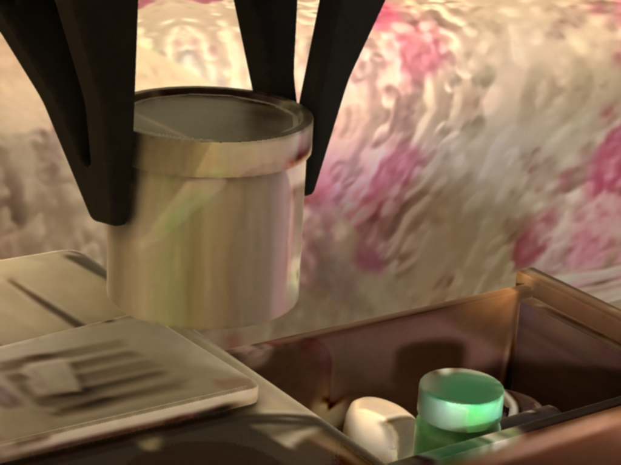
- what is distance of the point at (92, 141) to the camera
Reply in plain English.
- Close to 35.1 cm.
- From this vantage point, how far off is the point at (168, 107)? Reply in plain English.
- Somewhere near 37.8 cm.
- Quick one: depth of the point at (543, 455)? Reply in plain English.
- Estimated at 49.4 cm.
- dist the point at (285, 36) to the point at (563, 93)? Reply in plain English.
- approx 85.8 cm
